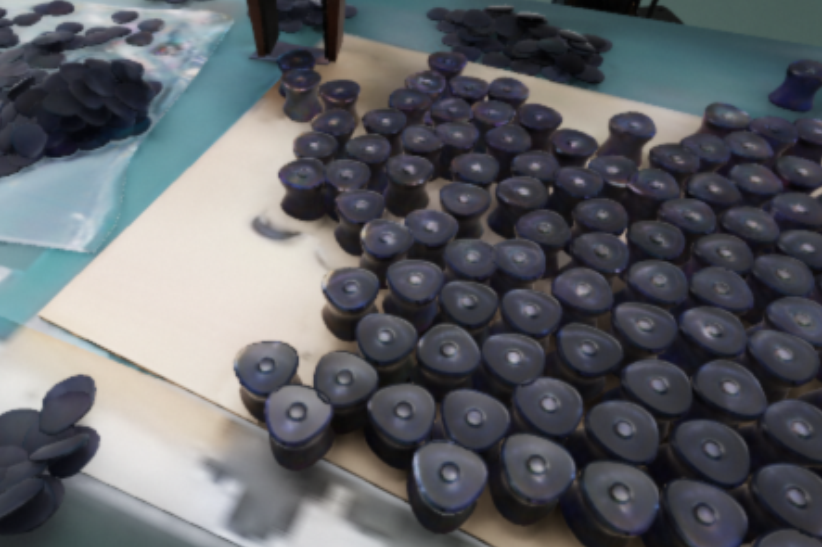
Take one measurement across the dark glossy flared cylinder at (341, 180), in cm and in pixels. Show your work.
True span ≈ 2.5 cm
Edge pixels: (324, 203), (357, 161)
Span in pixels = √((357 - 324)² + (203 - 161)²) = 53 px
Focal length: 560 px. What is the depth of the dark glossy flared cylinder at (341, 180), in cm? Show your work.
Depth = focal length · true span / span in pixels = 560 · 2.5 / 53 = 26.4 cm
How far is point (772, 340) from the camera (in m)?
0.20
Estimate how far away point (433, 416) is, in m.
0.18
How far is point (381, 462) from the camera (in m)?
0.20
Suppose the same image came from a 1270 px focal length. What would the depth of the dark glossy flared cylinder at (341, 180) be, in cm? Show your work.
Depth = focal length · true span / span in pixels = 1270 · 2.5 / 53 = 59.9 cm
